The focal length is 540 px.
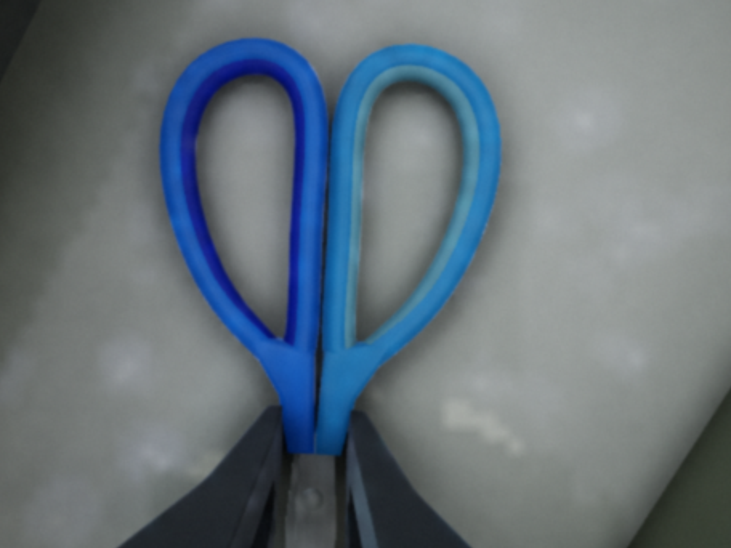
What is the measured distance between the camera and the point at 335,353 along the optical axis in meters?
0.11

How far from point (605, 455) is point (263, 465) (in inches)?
3.05

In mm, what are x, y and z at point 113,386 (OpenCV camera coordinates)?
(-55, 25, 112)

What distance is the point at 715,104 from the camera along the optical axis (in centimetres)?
11.7

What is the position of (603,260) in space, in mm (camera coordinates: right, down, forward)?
(49, -3, 118)

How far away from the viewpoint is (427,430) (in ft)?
0.39

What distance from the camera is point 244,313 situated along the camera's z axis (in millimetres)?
108

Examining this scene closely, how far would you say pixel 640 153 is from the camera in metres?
0.12

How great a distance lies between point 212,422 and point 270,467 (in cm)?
2.9

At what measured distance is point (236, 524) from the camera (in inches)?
2.58

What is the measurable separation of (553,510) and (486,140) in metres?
0.08

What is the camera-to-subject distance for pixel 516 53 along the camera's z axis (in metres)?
0.11

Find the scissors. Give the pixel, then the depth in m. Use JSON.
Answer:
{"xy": [347, 382], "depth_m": 0.110}

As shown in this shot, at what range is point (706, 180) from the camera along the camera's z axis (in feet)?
0.39

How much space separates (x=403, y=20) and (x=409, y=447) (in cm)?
9.0
